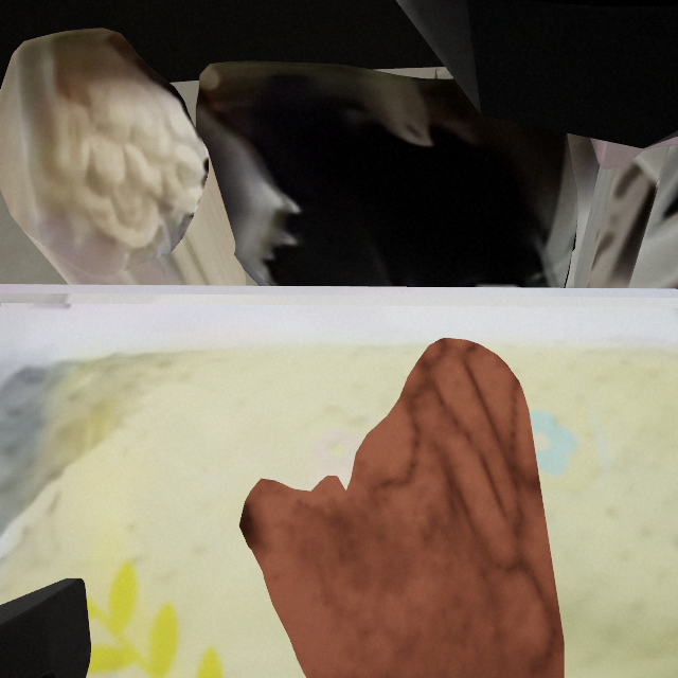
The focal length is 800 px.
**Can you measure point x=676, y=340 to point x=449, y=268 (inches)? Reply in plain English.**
The estimated distance from point x=449, y=268 to point x=676, y=340 is 17 in.

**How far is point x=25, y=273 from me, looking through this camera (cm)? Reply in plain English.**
In camera coordinates, point x=25, y=273 has a depth of 71 cm.

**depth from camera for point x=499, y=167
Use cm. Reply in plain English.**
Point x=499, y=167 appears at a camera distance of 67 cm.

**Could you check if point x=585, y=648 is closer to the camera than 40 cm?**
Yes

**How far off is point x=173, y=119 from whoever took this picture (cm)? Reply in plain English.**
Point x=173, y=119 lies at roughly 51 cm from the camera.

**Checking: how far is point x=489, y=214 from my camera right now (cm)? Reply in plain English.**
The estimated depth of point x=489, y=214 from the camera is 67 cm.

